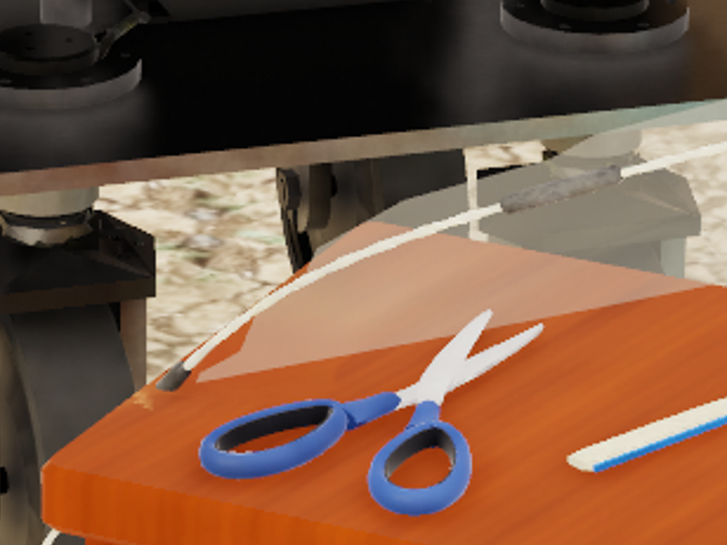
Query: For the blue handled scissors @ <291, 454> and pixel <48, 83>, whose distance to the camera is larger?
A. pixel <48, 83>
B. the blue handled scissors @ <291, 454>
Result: A
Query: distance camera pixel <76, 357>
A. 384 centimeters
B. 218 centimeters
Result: B
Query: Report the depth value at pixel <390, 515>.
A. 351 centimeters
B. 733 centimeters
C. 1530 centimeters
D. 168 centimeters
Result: D
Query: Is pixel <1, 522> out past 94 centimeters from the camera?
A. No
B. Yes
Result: B
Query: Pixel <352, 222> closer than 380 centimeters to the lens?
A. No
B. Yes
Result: B
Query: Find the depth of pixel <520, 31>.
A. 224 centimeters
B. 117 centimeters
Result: A
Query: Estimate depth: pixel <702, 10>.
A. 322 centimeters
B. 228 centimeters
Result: B
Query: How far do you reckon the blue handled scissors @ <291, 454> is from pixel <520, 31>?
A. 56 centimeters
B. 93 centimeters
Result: A
